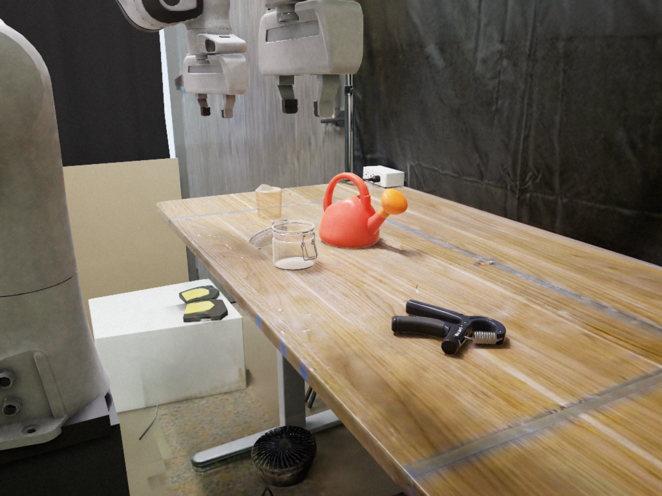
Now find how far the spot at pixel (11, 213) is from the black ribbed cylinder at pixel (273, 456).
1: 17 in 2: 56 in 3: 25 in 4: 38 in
2
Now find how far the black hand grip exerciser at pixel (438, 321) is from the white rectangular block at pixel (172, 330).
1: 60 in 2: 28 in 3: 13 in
1
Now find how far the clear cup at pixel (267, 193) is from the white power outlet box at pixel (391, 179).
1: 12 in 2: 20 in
2
